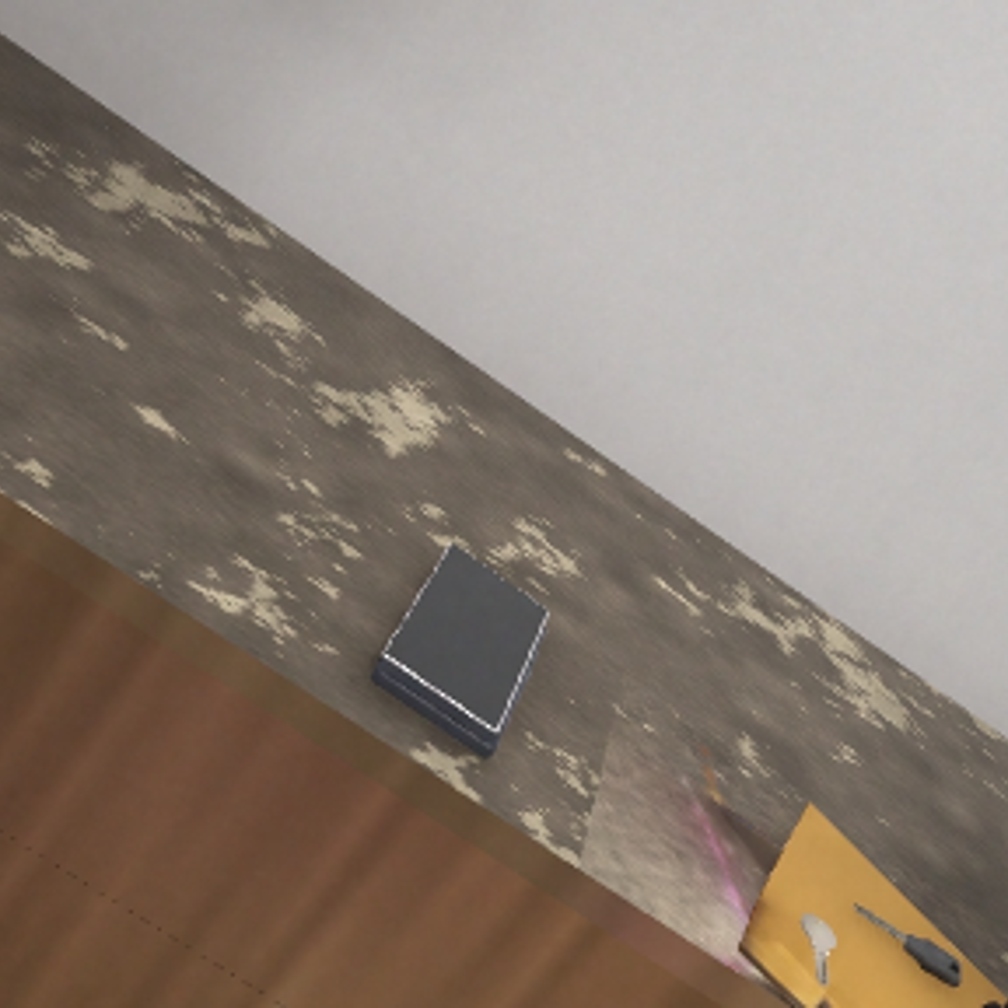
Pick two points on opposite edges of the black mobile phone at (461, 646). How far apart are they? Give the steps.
True size ≈ 7.8 cm
Edge pixels: (406, 613), (524, 685)
Apparent size = √((524 − 406)² + (685 − 613)²) = 138 px
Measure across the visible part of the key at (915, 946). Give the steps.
True size ≈ 7.7 cm
Edge pixels: (854, 903), (962, 980)
Apparent size = √((962 − 854)² + (980 − 903)²) = 133 px
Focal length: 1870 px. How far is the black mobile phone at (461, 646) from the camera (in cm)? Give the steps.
Distance = focal length × true size / apparent size = 1870 × 7.8 / 138 = 105.7 cm
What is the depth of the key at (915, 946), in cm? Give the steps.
Distance = focal length × true size / apparent size = 1870 × 7.7 / 133 = 108.3 cm
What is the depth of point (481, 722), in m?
0.98
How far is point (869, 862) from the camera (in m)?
1.17
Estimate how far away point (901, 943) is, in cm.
110.6
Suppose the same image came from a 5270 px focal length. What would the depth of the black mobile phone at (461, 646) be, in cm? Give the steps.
Distance = focal length × true size / apparent size = 5270 × 7.8 / 138 = 297.9 cm
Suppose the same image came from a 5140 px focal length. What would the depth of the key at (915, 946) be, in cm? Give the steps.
Distance = focal length × true size / apparent size = 5140 × 7.7 / 133 = 297.6 cm
